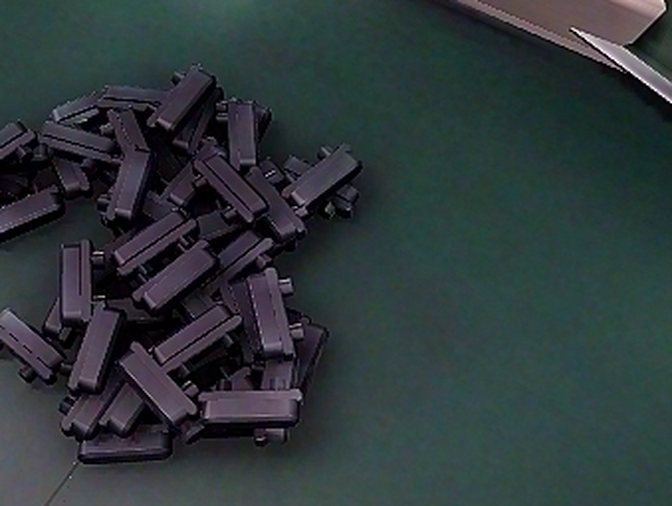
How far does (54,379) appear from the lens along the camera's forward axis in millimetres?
161

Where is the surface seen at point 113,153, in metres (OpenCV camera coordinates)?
(-0.034, -0.015, 0.175)

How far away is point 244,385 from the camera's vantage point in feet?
0.505

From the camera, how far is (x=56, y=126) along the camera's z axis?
177mm

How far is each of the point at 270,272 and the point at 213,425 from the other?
0.077 feet

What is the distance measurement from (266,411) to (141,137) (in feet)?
0.168

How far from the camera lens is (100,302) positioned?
15.7 cm

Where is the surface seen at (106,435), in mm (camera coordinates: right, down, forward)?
(-31, 25, 154)

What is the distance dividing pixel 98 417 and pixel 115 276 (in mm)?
23

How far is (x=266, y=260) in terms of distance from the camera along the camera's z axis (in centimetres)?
16.5

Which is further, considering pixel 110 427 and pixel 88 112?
pixel 88 112

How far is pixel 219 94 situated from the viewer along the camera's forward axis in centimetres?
18.0

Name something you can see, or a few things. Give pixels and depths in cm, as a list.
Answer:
- dark plastic component [266,401]: 14.9 cm

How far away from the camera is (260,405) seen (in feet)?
0.488

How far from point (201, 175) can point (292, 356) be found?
0.105ft

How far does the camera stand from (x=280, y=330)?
6.10 inches
